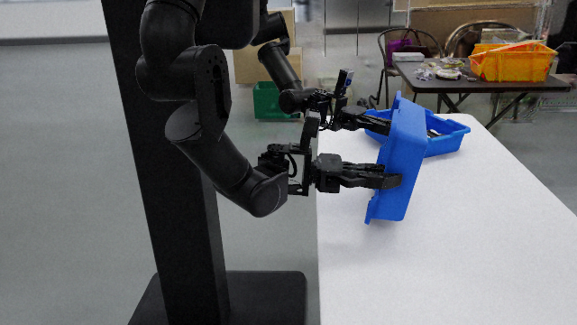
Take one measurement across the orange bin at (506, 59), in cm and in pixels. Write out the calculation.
Actual size ~ 18.5 cm
Opposite edges: (513, 44), (514, 82)
Size in pixels = sqrt((514 - 513)**2 + (82 - 44)**2) = 38 px
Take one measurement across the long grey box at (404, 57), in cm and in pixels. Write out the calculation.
Actual size ~ 19.4 cm
Opposite edges: (392, 57), (424, 57)
Size in pixels = 424 - 392 = 32 px
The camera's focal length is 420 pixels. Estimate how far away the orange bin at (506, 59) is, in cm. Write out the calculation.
Depth = focal length * actual size / size in pixels = 420 * 18.5 / 38 = 204.5 cm
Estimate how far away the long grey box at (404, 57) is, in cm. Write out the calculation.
Depth = focal length * actual size / size in pixels = 420 * 19.4 / 32 = 254.6 cm
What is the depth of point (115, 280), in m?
2.021
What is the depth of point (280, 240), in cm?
226.2
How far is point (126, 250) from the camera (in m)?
2.240
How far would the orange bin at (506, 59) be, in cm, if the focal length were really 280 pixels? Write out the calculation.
Depth = focal length * actual size / size in pixels = 280 * 18.5 / 38 = 136.3 cm
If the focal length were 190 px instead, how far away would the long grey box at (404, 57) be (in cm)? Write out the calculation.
Depth = focal length * actual size / size in pixels = 190 * 19.4 / 32 = 115.2 cm
